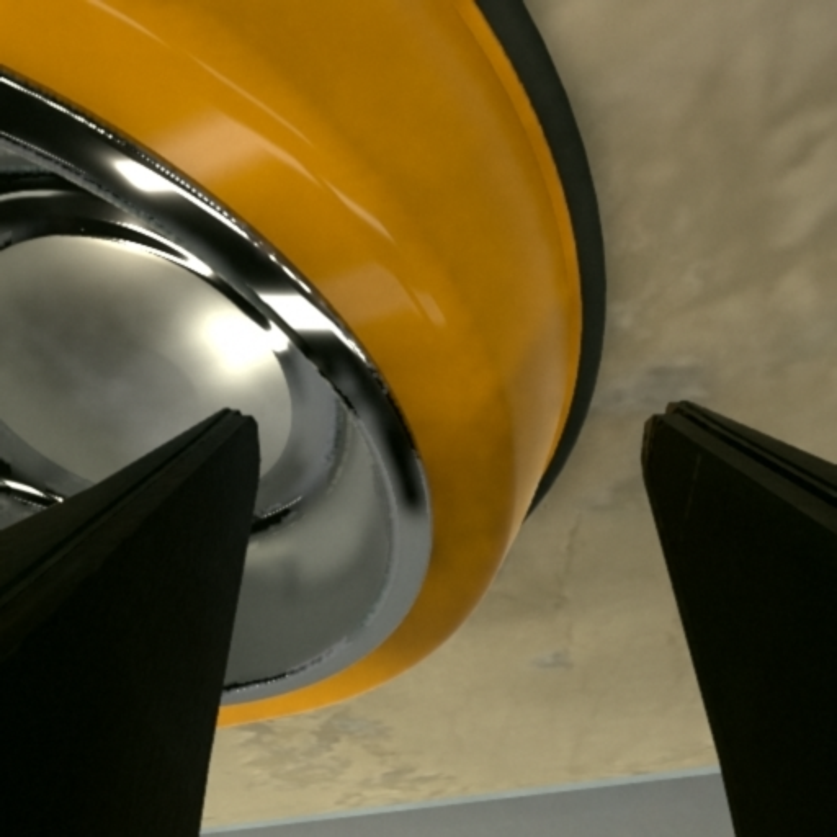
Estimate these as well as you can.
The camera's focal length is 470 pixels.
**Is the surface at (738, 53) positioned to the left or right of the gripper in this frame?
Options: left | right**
right

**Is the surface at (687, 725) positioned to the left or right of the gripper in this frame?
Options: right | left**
right

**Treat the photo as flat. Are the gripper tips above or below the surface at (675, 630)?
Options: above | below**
above

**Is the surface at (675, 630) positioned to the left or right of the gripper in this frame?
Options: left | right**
right

